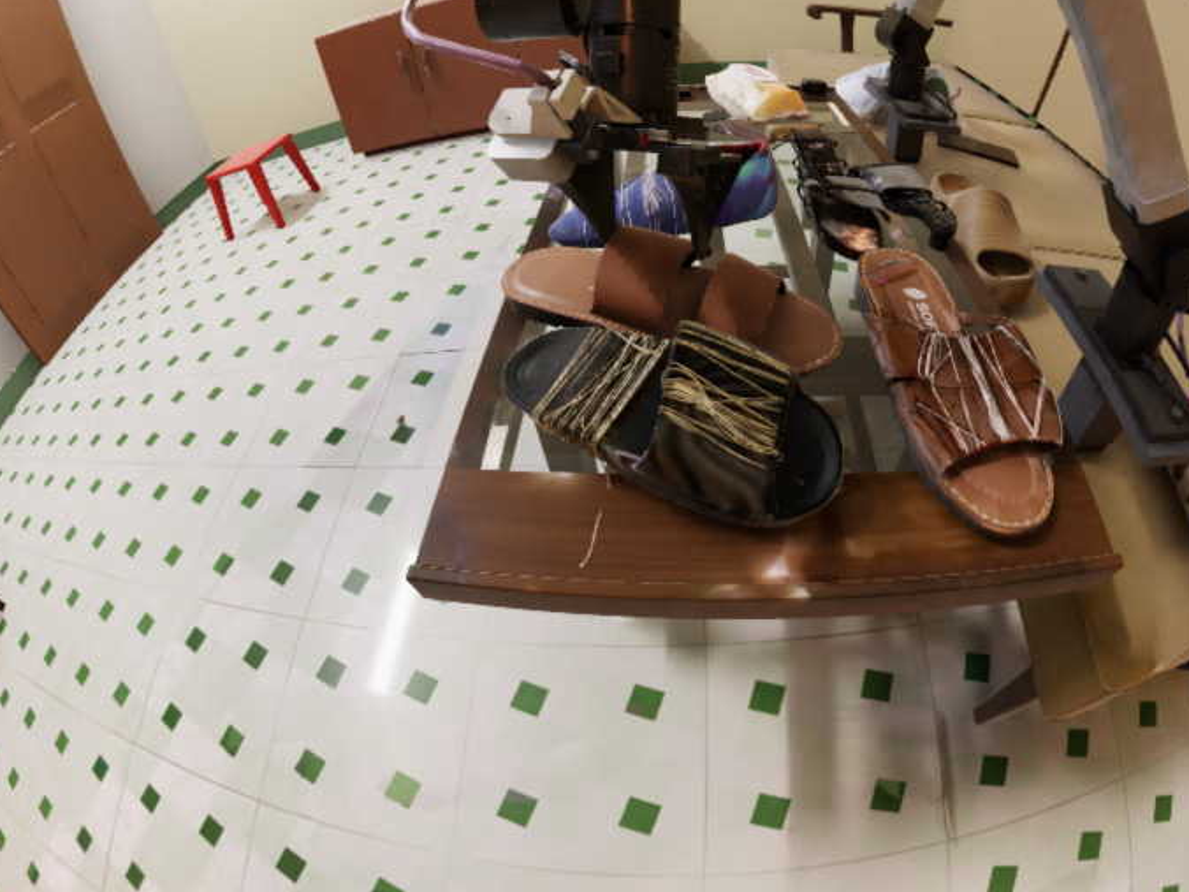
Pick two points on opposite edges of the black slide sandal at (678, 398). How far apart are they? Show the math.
True size ≈ 9.9 cm
Opposite edges: (653, 492), (700, 323)
Size in the image = sqrt((700 - 653)^2 + (492 - 323)^2) = 175 px
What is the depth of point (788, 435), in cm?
31.0
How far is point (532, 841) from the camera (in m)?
0.516
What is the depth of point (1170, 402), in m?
0.261
